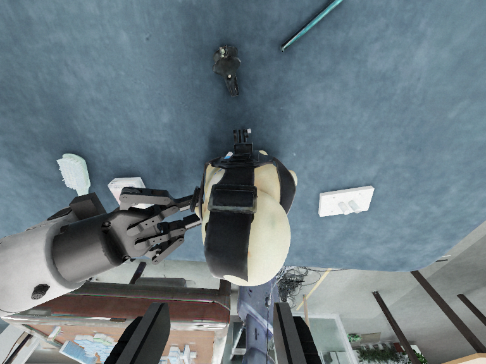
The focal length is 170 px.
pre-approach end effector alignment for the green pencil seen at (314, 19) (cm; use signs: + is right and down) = (9.5, -22.8)
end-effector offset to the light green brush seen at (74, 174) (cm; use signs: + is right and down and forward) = (-29.1, -3.5, 22.7)
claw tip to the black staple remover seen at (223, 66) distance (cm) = 23.5
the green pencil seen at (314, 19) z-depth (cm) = 19.2
